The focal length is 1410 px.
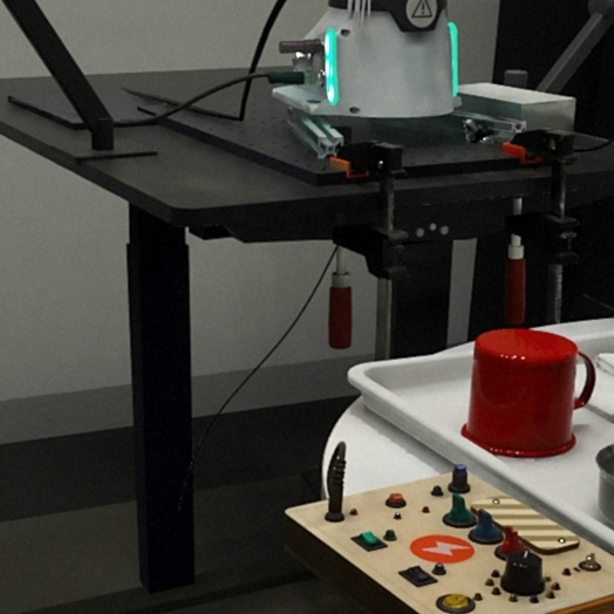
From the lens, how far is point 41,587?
241.5 centimetres

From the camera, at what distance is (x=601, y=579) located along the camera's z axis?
2.744 feet

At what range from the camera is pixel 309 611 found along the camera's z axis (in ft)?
7.73

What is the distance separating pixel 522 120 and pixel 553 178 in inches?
7.90

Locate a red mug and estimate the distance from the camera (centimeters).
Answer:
(534, 376), 106.6 centimeters

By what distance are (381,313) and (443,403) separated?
0.598 ft

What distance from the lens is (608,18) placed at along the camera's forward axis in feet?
5.88

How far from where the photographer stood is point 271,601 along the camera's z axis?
7.823 feet

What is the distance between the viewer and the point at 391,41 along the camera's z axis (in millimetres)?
1460

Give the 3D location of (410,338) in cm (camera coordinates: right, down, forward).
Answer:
(10.9, 3.3, 149.1)

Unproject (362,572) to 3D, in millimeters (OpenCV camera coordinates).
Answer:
(34, 160, 841)

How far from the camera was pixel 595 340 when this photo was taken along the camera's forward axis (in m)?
1.31

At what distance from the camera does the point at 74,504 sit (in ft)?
9.03

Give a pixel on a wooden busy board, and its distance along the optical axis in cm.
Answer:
(469, 563), 85.4 cm
